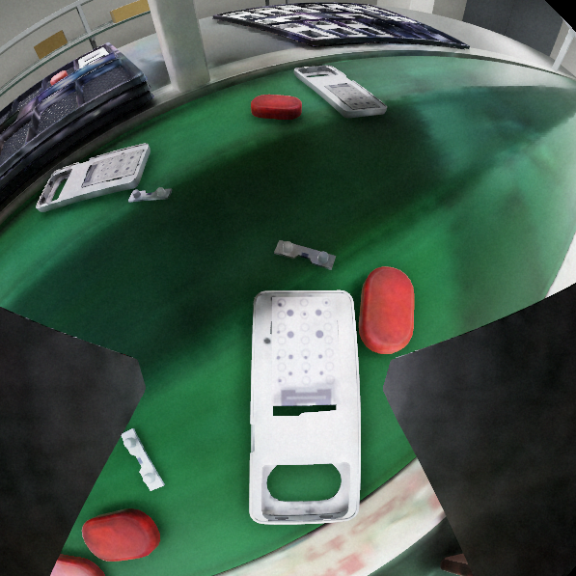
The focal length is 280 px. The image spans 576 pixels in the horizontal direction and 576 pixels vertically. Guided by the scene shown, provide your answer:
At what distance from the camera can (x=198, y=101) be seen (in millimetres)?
286

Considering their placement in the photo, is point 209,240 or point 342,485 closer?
point 342,485

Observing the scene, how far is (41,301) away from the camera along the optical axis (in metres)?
0.175

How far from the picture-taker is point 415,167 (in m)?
0.237

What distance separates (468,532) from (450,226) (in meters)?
0.228

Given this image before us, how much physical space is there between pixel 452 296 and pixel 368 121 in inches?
8.30

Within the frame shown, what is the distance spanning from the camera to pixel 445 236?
0.668 ft

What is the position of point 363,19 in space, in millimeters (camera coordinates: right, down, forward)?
(195, -645, 441)

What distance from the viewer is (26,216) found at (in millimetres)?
218

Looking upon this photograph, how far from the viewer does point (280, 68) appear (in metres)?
0.315

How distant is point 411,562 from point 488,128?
493 millimetres

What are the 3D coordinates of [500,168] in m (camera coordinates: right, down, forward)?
(0.259, -0.146, 0.252)

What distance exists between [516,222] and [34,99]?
2.318 ft

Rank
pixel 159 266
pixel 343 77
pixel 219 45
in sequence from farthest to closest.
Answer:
pixel 219 45 → pixel 343 77 → pixel 159 266

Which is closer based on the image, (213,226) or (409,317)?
(409,317)

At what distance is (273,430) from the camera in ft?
0.449

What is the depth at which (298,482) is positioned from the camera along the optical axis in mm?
133
